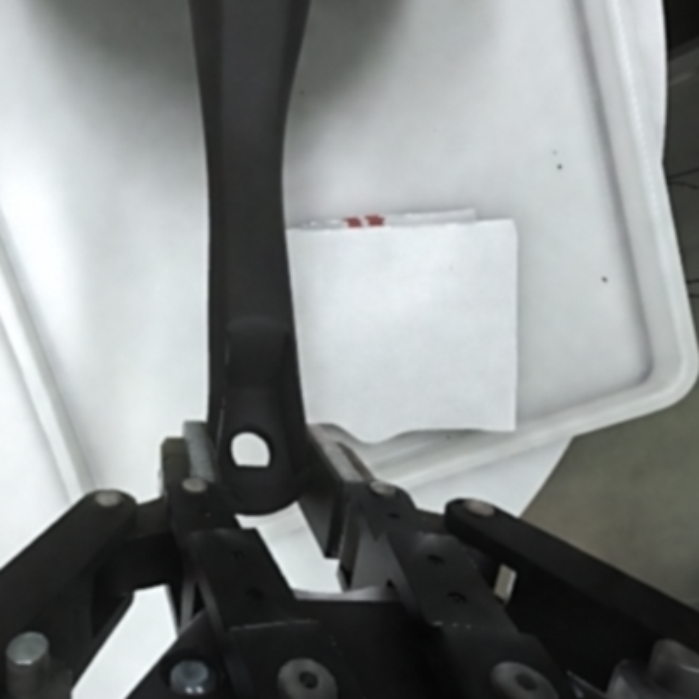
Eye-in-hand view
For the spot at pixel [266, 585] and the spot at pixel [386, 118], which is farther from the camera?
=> spot at pixel [386, 118]
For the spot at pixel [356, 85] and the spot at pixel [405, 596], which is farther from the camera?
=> spot at pixel [356, 85]
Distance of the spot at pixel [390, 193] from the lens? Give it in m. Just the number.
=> 0.427
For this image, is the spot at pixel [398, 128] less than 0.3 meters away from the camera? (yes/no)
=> No.
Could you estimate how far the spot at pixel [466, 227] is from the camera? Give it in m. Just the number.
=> 0.417
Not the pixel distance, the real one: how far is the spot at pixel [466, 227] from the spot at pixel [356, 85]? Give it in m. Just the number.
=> 0.122
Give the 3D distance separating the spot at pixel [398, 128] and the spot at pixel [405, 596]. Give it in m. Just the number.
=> 0.383
